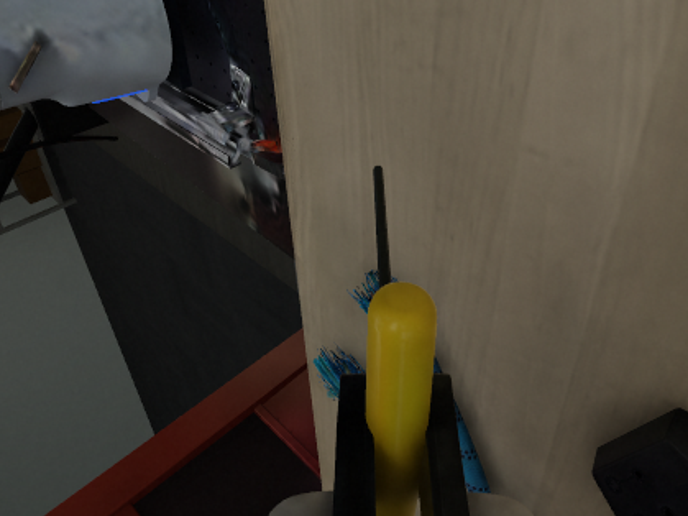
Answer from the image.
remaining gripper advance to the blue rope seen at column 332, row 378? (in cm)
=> Roughly 16.9 cm.
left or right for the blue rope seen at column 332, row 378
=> Left.
